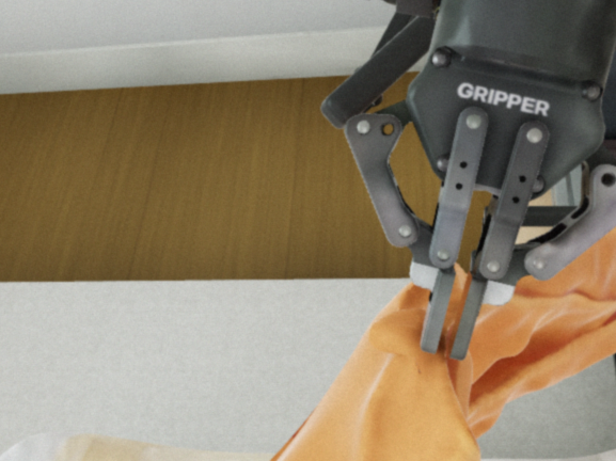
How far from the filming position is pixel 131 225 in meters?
2.20

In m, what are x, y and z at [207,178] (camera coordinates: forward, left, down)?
(2.275, 0.280, -0.144)

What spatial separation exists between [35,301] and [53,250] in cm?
17.0

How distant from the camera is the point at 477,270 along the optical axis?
35.3 centimetres

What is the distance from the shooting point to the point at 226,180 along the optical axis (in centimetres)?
226.1

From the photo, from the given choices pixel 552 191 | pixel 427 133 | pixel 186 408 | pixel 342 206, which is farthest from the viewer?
pixel 342 206

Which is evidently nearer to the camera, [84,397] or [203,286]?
[84,397]

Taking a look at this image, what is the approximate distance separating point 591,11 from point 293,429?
154.3cm

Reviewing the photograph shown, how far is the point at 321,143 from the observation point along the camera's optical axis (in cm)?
230.9

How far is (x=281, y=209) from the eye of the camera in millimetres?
2172

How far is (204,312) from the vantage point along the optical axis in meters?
1.98

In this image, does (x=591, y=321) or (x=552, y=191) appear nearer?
(x=591, y=321)

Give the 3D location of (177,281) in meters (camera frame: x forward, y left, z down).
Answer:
(2.052, 0.328, 0.128)

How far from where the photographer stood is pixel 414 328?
1.219 feet

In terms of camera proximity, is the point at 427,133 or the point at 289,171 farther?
the point at 289,171

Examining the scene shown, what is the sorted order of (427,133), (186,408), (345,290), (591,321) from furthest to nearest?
(345,290) > (186,408) > (591,321) > (427,133)

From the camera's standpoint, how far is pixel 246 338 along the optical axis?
1.92 meters

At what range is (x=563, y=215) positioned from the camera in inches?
42.34

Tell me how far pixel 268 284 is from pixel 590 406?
31.08 inches

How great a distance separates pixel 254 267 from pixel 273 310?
149mm

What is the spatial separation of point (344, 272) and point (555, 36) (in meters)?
1.72

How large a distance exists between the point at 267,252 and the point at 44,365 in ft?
1.99

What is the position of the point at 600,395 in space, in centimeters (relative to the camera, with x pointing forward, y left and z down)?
(172.8, -62.0, 34.9)
